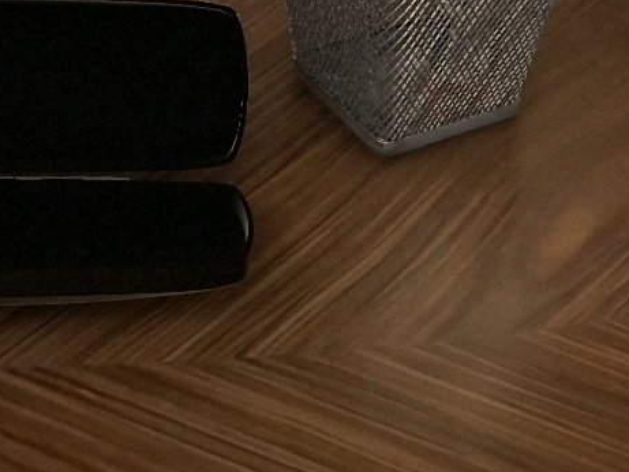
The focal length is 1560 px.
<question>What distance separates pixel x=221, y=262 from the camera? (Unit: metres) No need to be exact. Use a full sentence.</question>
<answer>The picture puts pixel x=221, y=262 at a depth of 0.49 meters.</answer>
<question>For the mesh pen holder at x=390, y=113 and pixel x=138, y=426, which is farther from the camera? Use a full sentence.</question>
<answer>Of the mesh pen holder at x=390, y=113 and pixel x=138, y=426, the one with the larger depth is the mesh pen holder at x=390, y=113.</answer>
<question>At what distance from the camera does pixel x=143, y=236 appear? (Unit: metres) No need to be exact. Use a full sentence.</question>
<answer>The camera's distance to pixel x=143, y=236 comes out to 0.53 meters.</answer>
